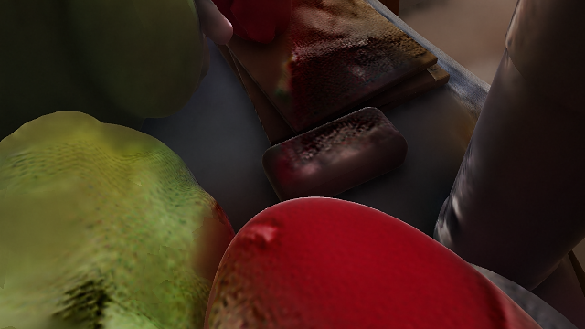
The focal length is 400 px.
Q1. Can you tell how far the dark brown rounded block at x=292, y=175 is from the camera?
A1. About 243 millimeters.

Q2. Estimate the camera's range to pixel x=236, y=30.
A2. About 327 millimeters.

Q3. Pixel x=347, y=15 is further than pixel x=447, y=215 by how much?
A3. About 131 millimeters.

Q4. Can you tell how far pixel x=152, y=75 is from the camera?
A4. About 213 millimeters.

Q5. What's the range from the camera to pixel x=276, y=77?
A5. About 305 millimeters.

